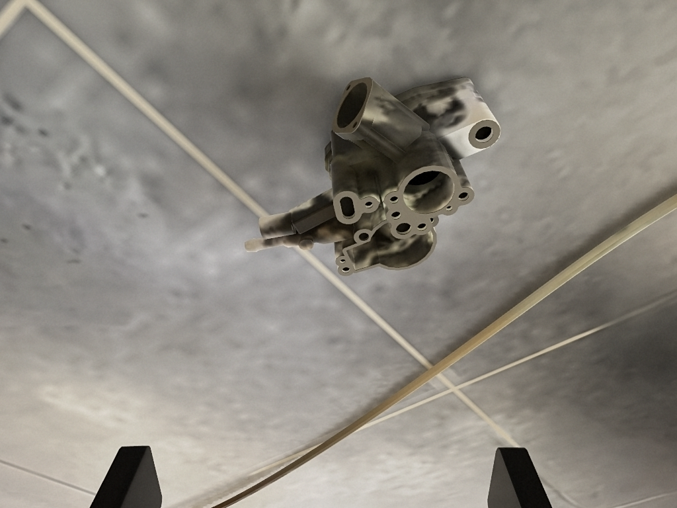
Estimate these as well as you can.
| the carburettor at (383, 178) camera distance | 0.231 m |
| distance from camera to the spot at pixel (364, 207) | 0.225 m |
| proximity winner the spot at pixel (508, 499) vs the spot at pixel (355, 112) | the spot at pixel (508, 499) |
| the spot at pixel (452, 146) distance from lens | 0.236 m |
